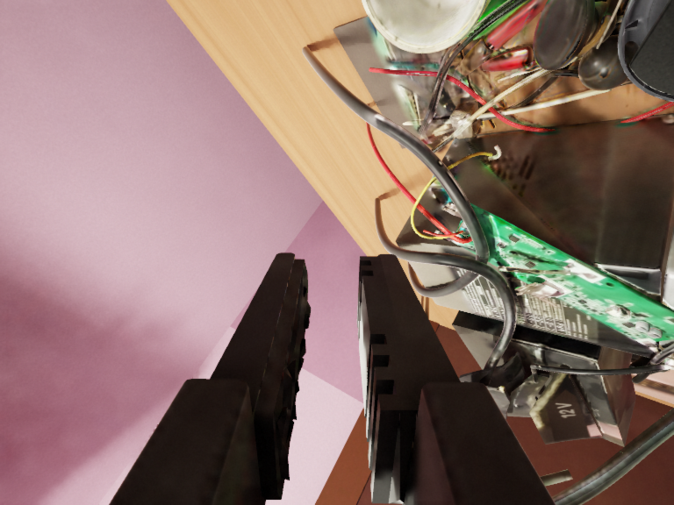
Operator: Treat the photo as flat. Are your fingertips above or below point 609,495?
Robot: Above
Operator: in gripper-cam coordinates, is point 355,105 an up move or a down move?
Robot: Up
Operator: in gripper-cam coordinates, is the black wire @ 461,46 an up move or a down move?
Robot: Up
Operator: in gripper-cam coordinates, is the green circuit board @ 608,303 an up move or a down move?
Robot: Down
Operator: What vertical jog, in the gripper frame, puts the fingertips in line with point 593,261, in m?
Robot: Down 0.053 m
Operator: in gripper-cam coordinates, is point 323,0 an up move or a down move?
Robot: Up
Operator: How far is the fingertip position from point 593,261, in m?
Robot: Approx. 0.201 m
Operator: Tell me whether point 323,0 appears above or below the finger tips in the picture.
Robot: Above
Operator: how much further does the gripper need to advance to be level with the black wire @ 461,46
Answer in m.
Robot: Approx. 0.220 m
